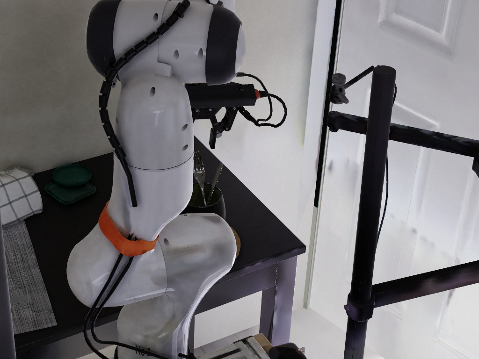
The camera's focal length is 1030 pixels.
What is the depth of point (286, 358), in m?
1.815
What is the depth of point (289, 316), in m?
2.265
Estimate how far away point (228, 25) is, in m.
1.368
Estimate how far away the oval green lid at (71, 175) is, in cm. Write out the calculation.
Actual size ≈ 8.6 cm
Edge pixels: (52, 175), (91, 175)
Size in pixels = 91 - 52 = 39 px
Distance = focal length * actual size / size in pixels = 1030 * 8.6 / 39 = 227.1 cm
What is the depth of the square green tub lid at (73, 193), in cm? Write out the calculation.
Actual size ≈ 9.8 cm
Edge pixels: (48, 193), (93, 193)
Size in pixels = 93 - 48 = 45 px
Distance = focal length * actual size / size in pixels = 1030 * 9.8 / 45 = 224.3 cm
